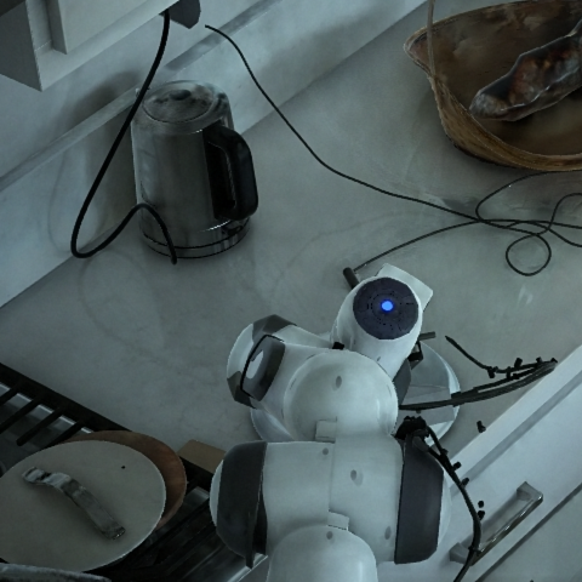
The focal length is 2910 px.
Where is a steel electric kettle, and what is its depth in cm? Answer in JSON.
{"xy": [193, 175], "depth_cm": 354.1}
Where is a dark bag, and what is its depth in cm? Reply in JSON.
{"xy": [497, 101], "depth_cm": 373.3}
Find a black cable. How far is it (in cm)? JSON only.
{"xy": [351, 278], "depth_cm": 354.7}
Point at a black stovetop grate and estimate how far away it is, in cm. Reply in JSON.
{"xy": [55, 401], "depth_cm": 333.1}
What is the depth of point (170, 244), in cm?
356.4
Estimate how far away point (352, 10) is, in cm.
391.9
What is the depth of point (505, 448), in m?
3.424
